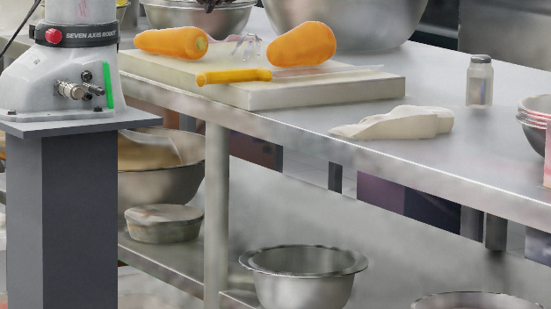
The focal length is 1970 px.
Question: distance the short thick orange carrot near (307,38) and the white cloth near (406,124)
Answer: 0.44 m

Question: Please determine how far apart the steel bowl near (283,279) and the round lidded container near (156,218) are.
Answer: 0.56 m

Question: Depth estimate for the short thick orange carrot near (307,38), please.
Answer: 3.29 m

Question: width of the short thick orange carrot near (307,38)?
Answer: 0.06 m

